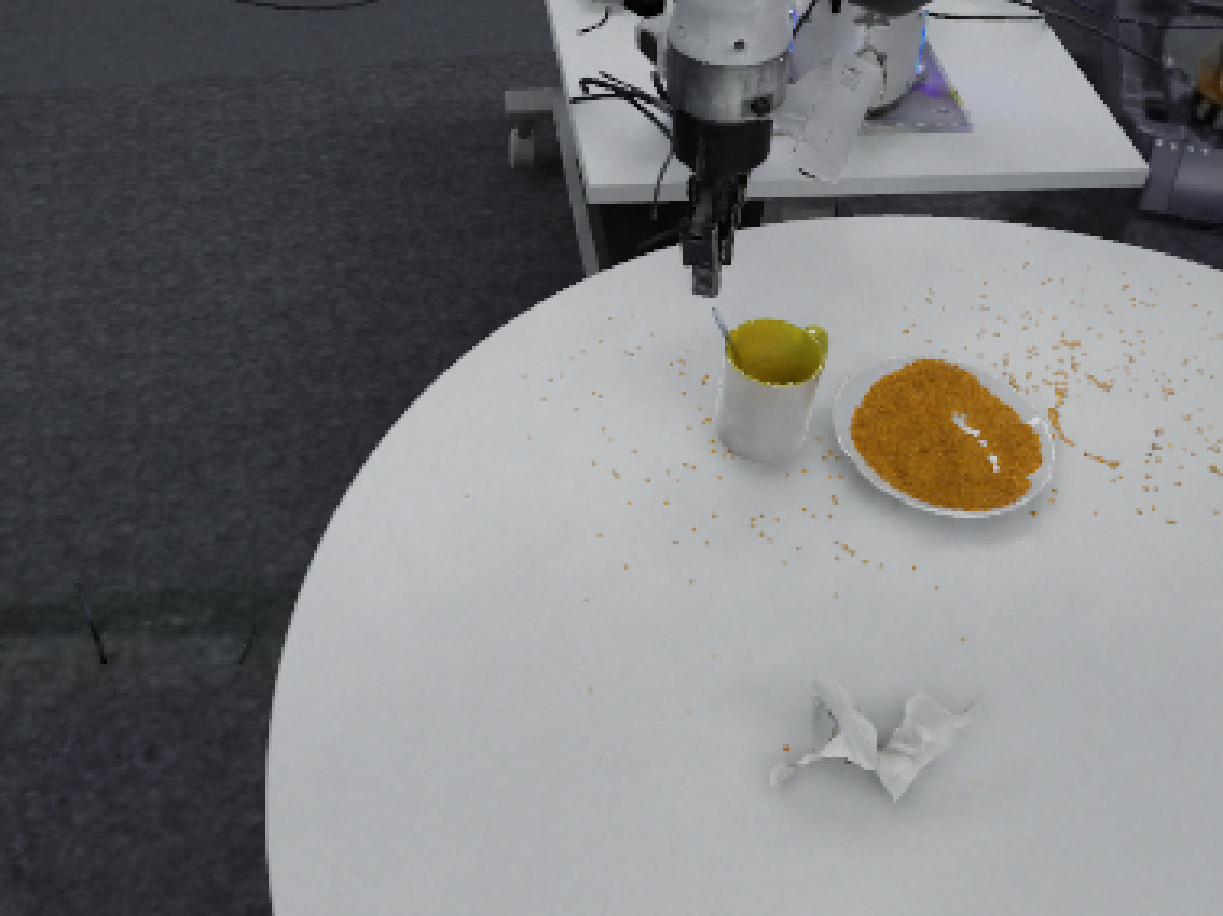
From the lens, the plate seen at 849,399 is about 4 ft away.
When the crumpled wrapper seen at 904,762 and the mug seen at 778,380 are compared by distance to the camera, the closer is the crumpled wrapper.
